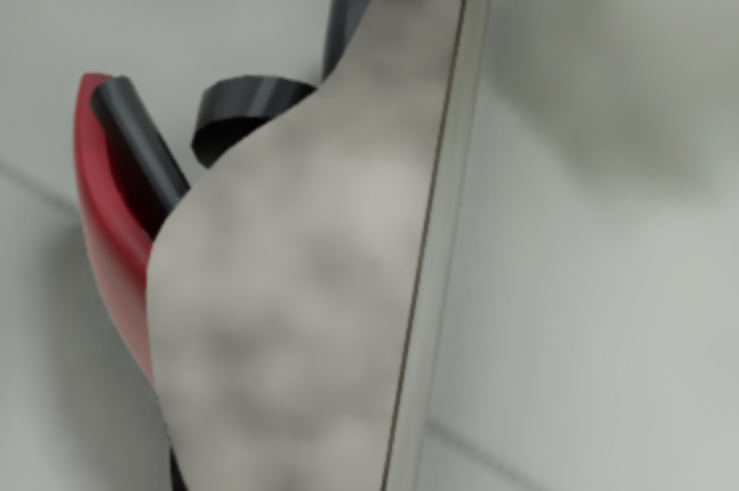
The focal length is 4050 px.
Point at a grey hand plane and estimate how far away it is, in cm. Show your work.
Pixel: (266, 327)
Opposite edges: (73, 157), (459, 215)
Span in the image = sqrt((459 - 73)^2 + (215 - 157)^2) = 390 px
Real span ≈ 5.8 cm
Depth = focal length * real span / span in the image = 4050 * 5.8 / 390 = 60.2 cm
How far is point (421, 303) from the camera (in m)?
0.565
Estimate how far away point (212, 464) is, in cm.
54.6
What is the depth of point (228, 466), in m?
0.545
